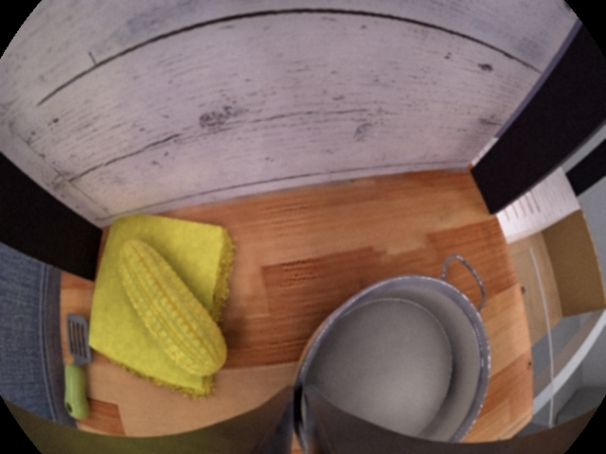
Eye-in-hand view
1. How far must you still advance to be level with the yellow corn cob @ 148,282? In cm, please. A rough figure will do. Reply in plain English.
It's 3 centimeters.
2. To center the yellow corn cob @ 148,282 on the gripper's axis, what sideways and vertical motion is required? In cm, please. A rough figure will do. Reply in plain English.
Shift 8 centimeters left and 3 centimeters up.
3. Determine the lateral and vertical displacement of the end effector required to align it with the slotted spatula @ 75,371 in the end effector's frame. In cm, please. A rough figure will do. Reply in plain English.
The gripper should go 17 centimeters left and 4 centimeters down.
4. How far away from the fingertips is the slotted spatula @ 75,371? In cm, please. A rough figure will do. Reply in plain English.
17 centimeters in a straight line.
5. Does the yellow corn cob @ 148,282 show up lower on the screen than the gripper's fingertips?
No.
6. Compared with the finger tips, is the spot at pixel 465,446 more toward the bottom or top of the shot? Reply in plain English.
The spot at pixel 465,446 is nearer the bottom of the shot than the finger tips.
